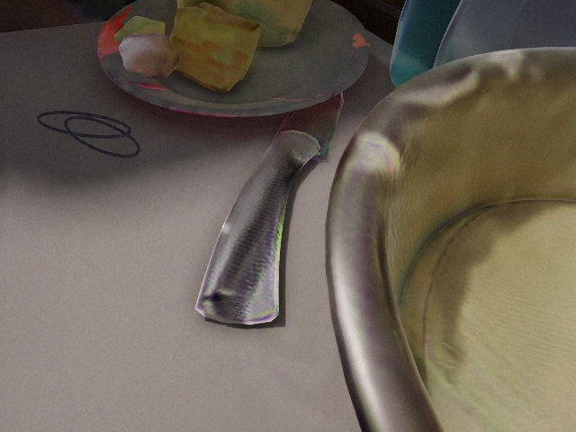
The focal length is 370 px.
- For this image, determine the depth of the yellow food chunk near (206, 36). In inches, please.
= 10
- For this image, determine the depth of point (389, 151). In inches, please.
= 4
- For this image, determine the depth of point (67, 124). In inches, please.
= 9
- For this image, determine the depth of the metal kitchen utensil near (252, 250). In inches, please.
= 6
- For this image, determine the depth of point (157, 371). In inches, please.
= 5
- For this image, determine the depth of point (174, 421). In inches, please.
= 5
